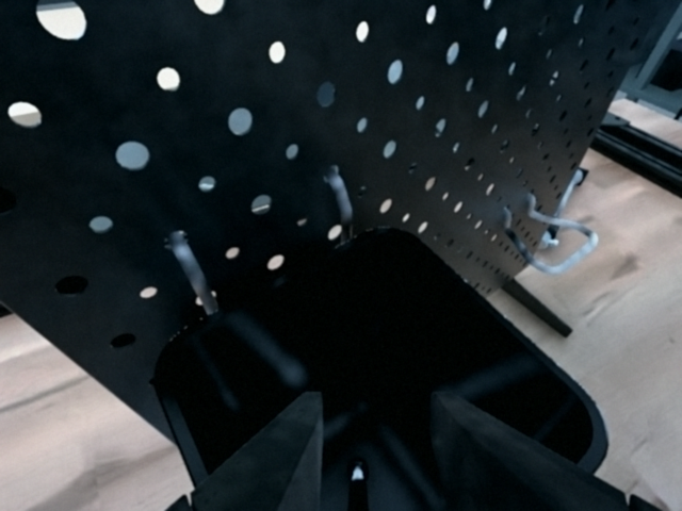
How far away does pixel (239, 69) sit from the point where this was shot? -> Roughly 79 mm.
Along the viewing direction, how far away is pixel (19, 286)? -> Roughly 77 mm.
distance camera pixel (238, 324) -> Roughly 107 mm.
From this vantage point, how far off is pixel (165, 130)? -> Roughly 77 mm.
